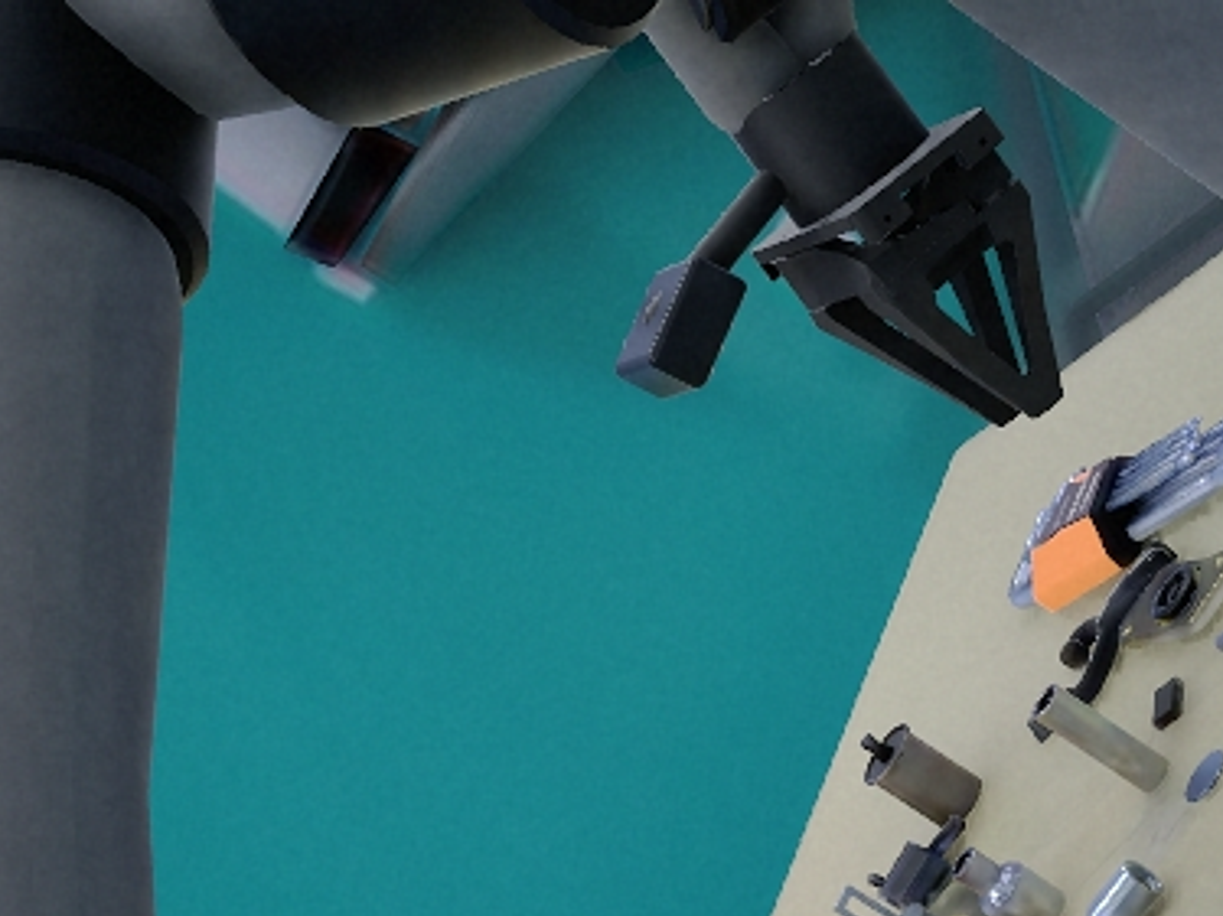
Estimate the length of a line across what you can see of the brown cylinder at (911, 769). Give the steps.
Real size: about 5.0 cm
Edge pixels: (862, 740), (974, 807)
Apparent size = sqrt((974 - 862)^2 + (807 - 740)^2) = 131 px
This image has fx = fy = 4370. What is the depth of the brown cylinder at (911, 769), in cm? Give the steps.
Depth = focal length * real size / apparent size = 4370 * 5.0 / 131 = 166.8 cm
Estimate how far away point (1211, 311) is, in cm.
175.8
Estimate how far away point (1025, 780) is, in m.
1.633
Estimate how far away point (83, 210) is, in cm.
83.2
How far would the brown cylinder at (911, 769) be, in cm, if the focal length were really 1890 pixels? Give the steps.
Depth = focal length * real size / apparent size = 1890 * 5.0 / 131 = 72.1 cm
